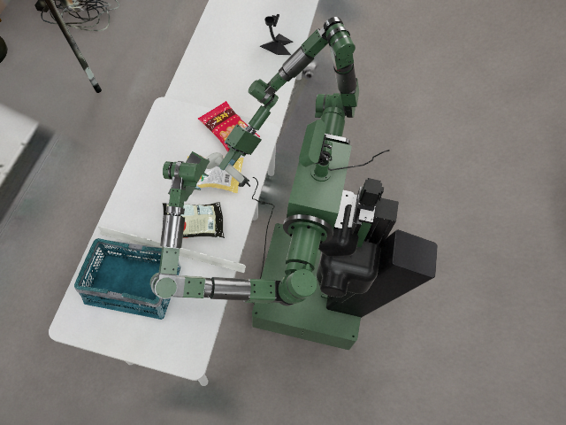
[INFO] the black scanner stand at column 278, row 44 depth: 2.5 meters.
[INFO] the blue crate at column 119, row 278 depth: 1.8 meters.
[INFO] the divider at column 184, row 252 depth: 1.9 meters.
